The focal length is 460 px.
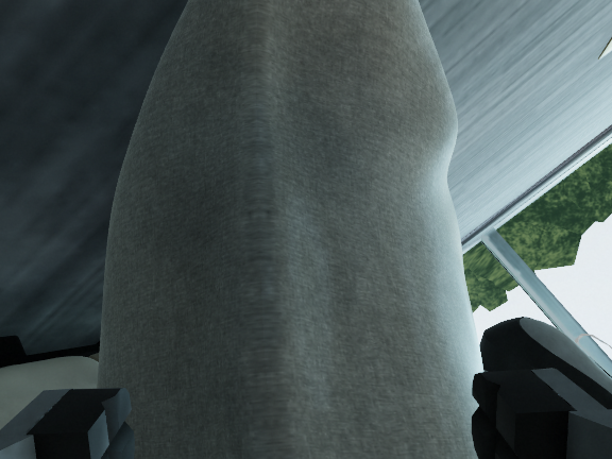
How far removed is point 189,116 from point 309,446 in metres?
0.117

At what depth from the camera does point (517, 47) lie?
559 mm

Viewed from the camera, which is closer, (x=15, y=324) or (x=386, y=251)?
(x=386, y=251)

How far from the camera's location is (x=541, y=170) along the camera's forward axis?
160.2cm

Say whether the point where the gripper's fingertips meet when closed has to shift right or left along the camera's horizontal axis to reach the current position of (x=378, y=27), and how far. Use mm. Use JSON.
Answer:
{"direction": "right", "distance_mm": 30}

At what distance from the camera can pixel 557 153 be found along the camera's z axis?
4.898ft

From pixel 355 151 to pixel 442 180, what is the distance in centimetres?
6.3

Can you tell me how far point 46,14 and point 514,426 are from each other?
0.234 meters

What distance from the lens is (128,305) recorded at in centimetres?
15.9

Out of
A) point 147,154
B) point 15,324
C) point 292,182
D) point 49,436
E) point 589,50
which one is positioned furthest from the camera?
point 589,50

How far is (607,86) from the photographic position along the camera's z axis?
3.544 feet

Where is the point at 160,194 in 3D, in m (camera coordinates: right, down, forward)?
(-0.050, -0.012, 0.160)

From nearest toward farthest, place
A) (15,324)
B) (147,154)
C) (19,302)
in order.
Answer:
(147,154) < (19,302) < (15,324)

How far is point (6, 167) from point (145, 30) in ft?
0.363

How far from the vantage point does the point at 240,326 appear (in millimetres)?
115

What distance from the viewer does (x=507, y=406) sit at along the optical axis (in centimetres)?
7.5

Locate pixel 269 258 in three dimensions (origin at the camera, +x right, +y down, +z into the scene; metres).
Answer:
(-0.010, 0.008, 0.123)

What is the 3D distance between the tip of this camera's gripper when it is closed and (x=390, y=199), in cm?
9.3

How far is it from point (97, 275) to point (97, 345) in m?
0.094

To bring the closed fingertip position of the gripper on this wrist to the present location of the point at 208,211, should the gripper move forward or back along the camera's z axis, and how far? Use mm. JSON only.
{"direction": "forward", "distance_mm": 51}

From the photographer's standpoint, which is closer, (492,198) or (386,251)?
(386,251)

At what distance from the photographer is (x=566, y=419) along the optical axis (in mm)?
72

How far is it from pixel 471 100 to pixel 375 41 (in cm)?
47.9

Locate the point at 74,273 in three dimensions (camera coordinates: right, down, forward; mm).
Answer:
(-196, 37, 388)

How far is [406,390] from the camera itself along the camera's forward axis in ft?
0.421

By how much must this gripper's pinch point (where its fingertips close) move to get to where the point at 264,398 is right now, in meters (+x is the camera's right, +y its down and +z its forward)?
(-0.009, 0.004, 0.015)

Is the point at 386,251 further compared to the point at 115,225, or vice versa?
the point at 115,225
